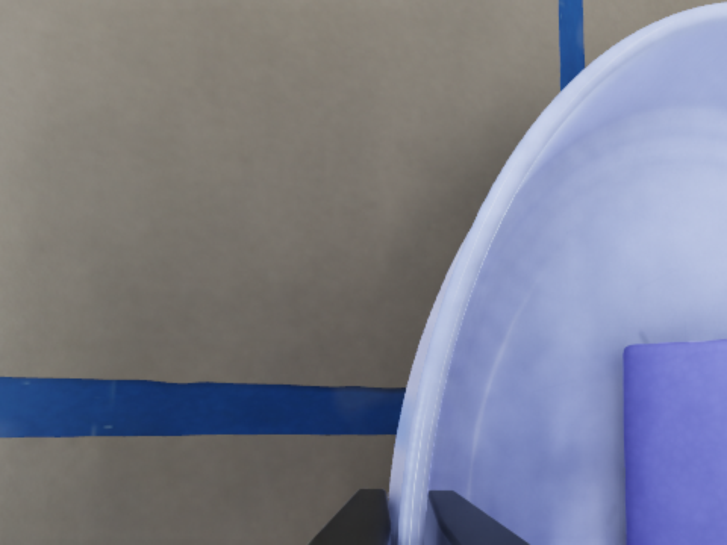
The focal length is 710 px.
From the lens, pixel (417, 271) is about 17.6 centimetres away.
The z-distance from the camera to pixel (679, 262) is 15.4 centimetres.
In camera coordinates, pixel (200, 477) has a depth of 14.3 centimetres.
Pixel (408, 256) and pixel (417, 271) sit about 0.4 centimetres from each other.
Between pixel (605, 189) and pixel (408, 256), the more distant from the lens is pixel (408, 256).
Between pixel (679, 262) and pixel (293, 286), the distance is 8.5 centimetres.
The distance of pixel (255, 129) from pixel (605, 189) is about 7.8 centimetres.
